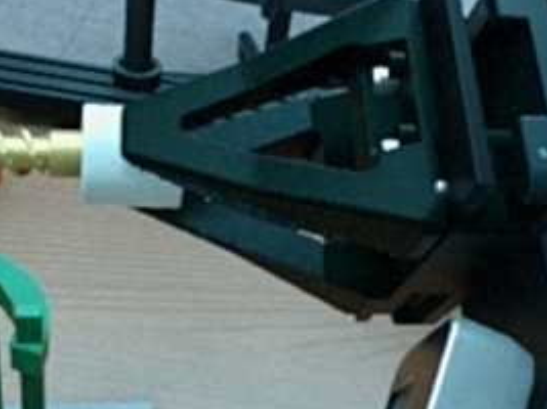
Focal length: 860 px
[request] Could you check which is nearer to the camera, the screw at (39, 154) or the spot at pixel (113, 281)?
A: the screw at (39, 154) B: the spot at pixel (113, 281)
[reply] A
[request] checking depth order, the spot at pixel (68, 180) or the spot at pixel (50, 291) nearer the camera?
A: the spot at pixel (50, 291) B: the spot at pixel (68, 180)
[reply] A
[request] i need the depth for the spot at pixel (289, 254)
A: 0.234 meters B: 0.115 meters
[reply] A
[request] closer one? the spot at pixel (230, 407) / the spot at pixel (466, 238)
A: the spot at pixel (230, 407) B: the spot at pixel (466, 238)
[reply] B
[request] Range to the spot at pixel (119, 248)?
A: 0.119 meters B: 0.207 meters C: 0.359 meters D: 0.623 meters
[reply] D
